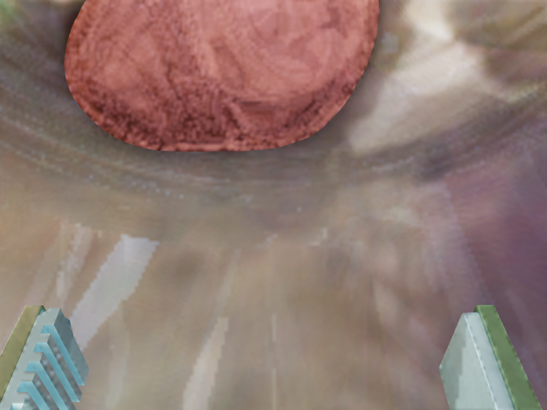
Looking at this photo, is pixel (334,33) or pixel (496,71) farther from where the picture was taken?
Pixel (496,71)
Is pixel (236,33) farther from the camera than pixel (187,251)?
No
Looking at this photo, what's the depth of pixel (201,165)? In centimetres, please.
About 32.5 centimeters
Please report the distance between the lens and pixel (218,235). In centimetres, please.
About 30.6 centimeters
